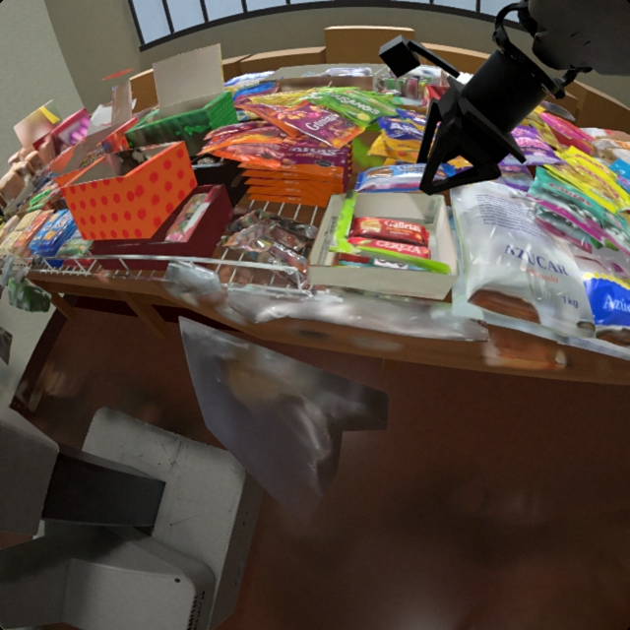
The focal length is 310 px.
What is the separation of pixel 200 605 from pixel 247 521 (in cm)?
25.4

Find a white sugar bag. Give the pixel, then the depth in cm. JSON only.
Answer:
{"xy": [534, 263], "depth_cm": 25.1}

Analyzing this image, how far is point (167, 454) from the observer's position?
62.2cm

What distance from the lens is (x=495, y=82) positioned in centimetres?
15.6

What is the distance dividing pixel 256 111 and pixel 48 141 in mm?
1010

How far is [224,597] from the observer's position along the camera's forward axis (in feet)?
1.544

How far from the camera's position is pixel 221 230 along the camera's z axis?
1.322ft

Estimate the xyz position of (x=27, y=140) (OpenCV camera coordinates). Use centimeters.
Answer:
(-101.5, -61.6, 60.1)

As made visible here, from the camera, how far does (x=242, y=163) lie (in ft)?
1.287

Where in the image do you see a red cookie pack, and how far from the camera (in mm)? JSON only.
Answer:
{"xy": [395, 230], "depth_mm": 348}

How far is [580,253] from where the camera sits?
25.8 cm

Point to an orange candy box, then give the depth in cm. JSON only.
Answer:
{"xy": [148, 173], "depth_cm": 30.7}

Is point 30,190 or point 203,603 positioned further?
point 30,190

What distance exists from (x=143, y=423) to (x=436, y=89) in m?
1.063

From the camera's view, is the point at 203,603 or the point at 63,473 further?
the point at 203,603

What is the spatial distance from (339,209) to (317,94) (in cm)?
23.7

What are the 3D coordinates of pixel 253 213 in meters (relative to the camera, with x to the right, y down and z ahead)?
(-0.073, -0.122, 0.346)

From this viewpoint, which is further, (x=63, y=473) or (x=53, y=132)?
(x=53, y=132)

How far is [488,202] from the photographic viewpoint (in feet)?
0.955

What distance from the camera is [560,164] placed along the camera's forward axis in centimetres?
30.1

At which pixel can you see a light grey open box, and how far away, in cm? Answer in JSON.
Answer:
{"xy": [431, 280], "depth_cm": 28.5}
